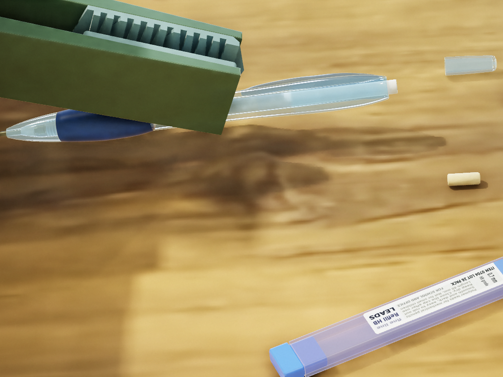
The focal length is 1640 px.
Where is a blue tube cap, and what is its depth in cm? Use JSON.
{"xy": [284, 364], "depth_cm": 43.3}
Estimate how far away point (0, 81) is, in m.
0.474
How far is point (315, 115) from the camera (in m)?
0.515
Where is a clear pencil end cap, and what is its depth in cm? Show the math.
Pixel: (484, 64)
Endpoints: (444, 66), (496, 63)
Apparent size = √((496 − 444)² + (66 − 63)²) = 52 px
True size ≈ 1.7 cm
Depth = focal length × true size ÷ apparent size = 1640 × 1.7 ÷ 52 = 53.6 cm
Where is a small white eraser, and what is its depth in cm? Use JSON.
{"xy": [458, 180], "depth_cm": 48.4}
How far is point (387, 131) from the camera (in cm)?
50.7
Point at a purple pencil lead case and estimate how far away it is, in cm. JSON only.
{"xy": [385, 330], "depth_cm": 43.9}
